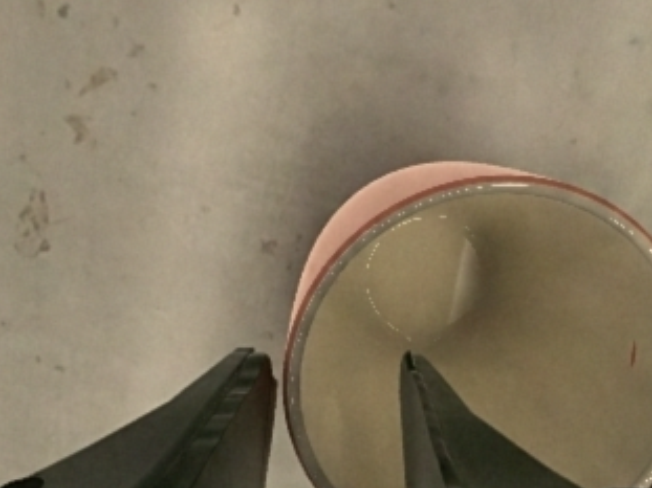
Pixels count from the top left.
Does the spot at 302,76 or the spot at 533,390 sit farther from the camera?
I think the spot at 302,76.
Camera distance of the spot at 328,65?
Roughly 22.5cm.
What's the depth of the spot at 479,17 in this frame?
Looks like 22.3cm.
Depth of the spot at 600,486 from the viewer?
Looks like 14.6cm.
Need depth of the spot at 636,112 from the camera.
I'd say 22.7cm.
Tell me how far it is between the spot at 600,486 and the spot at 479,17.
Around 14.4cm.
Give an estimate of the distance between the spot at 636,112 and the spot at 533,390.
9.9cm
